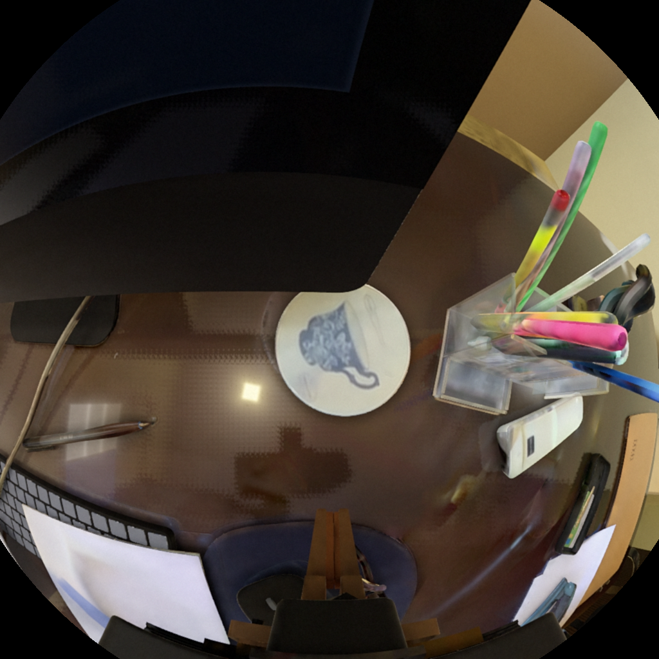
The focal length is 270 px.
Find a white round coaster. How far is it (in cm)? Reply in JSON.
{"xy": [336, 331], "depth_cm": 19.0}
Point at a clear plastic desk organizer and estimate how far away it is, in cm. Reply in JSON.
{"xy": [486, 358], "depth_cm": 17.4}
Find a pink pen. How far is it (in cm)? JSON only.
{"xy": [600, 340], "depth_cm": 5.0}
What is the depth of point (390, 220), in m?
0.073
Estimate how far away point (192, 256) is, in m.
0.084
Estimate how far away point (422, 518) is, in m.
0.172
